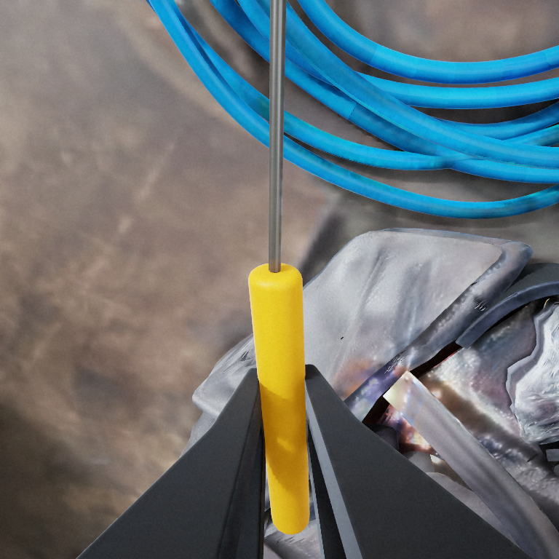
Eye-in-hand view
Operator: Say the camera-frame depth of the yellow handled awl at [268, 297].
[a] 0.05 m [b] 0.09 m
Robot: b
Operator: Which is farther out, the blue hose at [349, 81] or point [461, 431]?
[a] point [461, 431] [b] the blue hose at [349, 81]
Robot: a
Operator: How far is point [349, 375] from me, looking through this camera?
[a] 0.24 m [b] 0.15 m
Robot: a
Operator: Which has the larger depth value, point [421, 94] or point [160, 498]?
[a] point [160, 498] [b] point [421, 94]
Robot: b
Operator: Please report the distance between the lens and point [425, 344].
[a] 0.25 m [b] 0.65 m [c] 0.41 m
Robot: a
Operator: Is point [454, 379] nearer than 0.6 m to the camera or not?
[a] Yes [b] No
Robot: a
